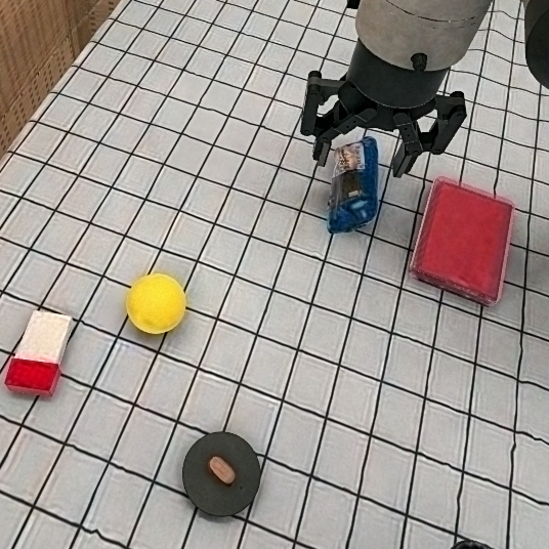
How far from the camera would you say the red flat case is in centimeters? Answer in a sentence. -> The red flat case appears at a camera distance of 62.0 cm.
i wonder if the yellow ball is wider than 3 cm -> yes
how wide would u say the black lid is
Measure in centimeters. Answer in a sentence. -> The width of the black lid is 6.0 cm.
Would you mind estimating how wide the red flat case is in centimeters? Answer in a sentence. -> Width-wise, the red flat case comes in at 8.7 cm.
